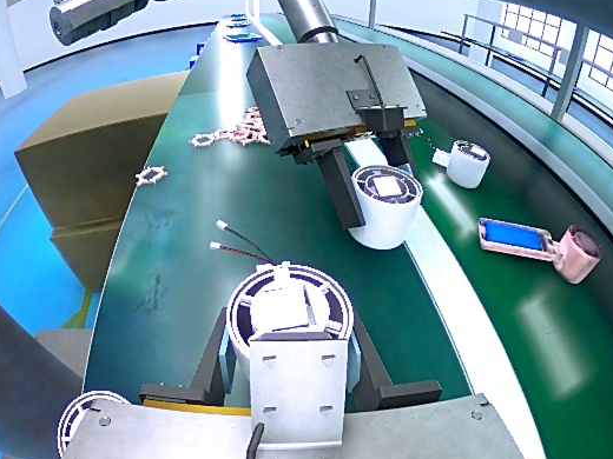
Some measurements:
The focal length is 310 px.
Operator: The point at column 178, row 390 and the white fan housing at column 387, row 223: which of them is farther from the lens? Answer in JSON.
Robot: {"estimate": "white fan housing at column 387, row 223"}
Operator: Depth estimate for the ring at column 256, row 317, please. In centimeters, please. Answer in JSON.
Robot: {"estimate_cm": 13.8}
Operator: Depth comparison between the pink handheld fan at column 502, row 235 and the point at column 185, row 366: which is farther? Answer in JSON.
Robot: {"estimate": "pink handheld fan at column 502, row 235"}
Operator: I'd like to know the distance between the point at column 185, row 366 and the point at column 311, row 67. In centimeters, please. Answer in JSON.
Robot: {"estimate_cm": 26.0}
Operator: How far is the pink handheld fan at column 502, row 235 away from the white fan housing at column 387, row 223, in centimeters? Answer in JSON.
Robot: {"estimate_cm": 20.2}
Operator: How far does the point at column 183, row 430 lie from the point of view of this shot, in centimeters? Answer in JSON.
Robot: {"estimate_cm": 7.9}
